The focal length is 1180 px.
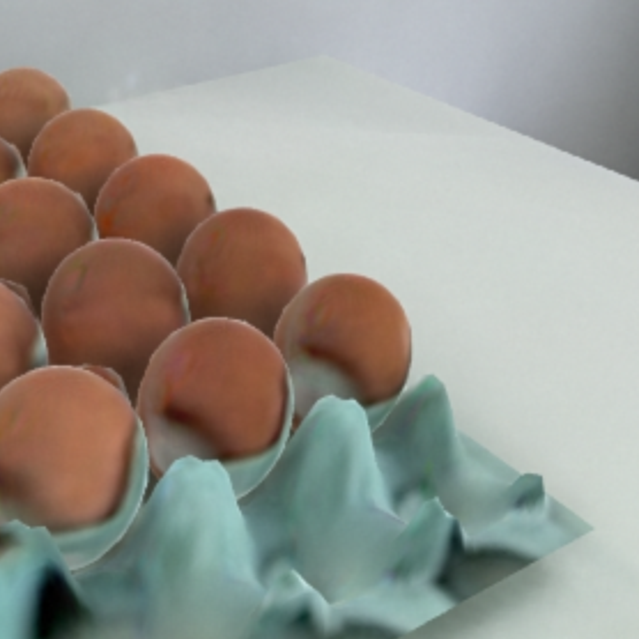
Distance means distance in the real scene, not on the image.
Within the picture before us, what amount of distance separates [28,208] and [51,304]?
0.04 m

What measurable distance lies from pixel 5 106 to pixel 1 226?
0.11 meters

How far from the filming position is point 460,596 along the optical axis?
11.93 inches

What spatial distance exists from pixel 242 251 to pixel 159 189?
0.154ft

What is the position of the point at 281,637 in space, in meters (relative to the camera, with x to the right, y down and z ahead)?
(-0.009, 0.073, 0.274)

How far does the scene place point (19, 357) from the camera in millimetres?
312

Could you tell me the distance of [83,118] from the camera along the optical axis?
427mm

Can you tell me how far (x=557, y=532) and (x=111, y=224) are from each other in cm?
17.6

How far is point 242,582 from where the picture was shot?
0.30 meters

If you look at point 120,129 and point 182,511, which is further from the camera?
point 120,129

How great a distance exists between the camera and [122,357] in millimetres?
338

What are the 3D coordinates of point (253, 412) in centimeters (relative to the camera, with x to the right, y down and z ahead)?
(-1.7, 2.4, 31.0)

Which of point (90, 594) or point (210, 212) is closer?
point (90, 594)

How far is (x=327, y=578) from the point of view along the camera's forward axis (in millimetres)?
320

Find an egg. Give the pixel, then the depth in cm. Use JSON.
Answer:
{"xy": [63, 444], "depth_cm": 27.6}

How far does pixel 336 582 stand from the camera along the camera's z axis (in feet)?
1.04

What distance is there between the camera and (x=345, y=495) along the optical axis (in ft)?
1.07

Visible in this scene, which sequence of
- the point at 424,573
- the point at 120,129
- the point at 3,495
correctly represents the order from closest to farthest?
1. the point at 3,495
2. the point at 424,573
3. the point at 120,129
